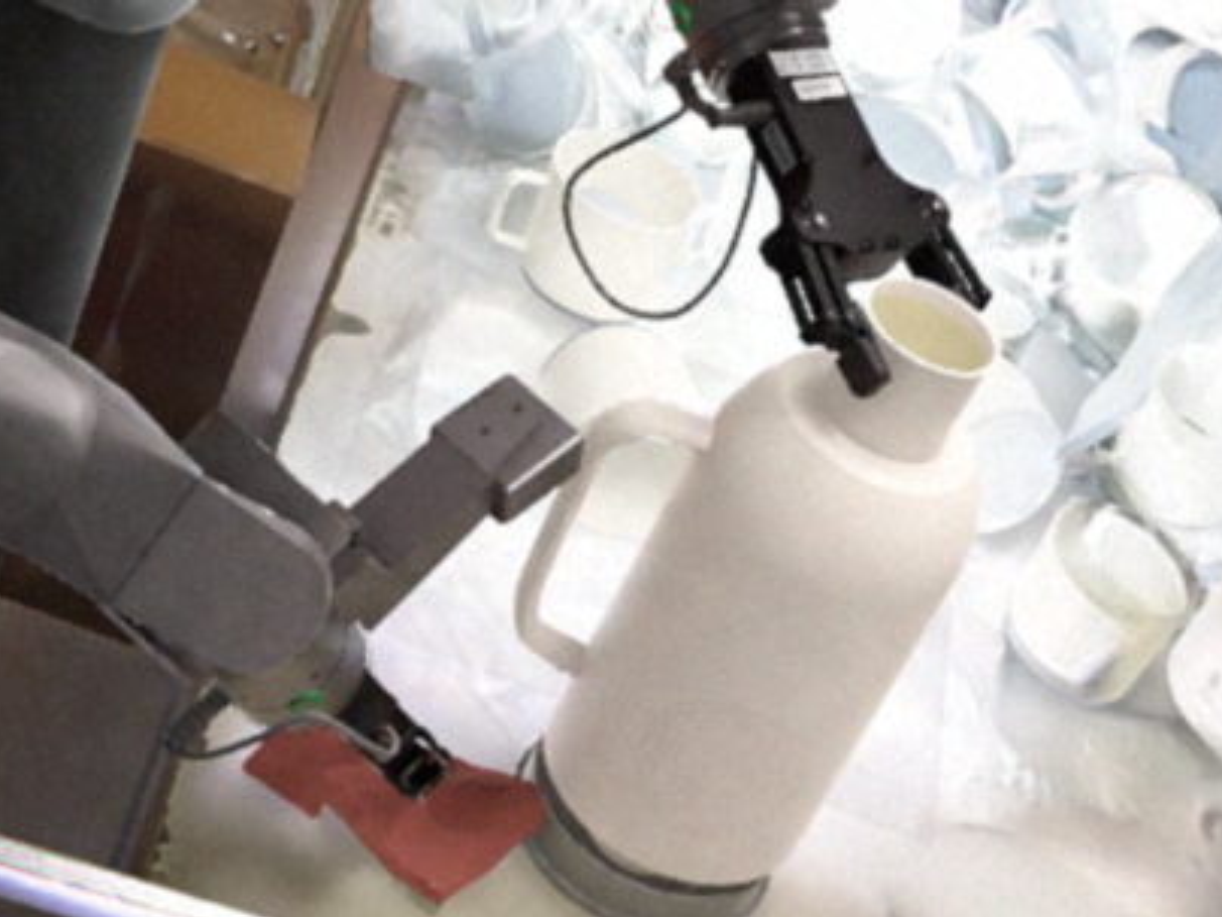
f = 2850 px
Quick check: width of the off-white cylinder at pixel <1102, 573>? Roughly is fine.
8 cm

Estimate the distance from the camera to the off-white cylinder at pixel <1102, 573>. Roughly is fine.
161 cm

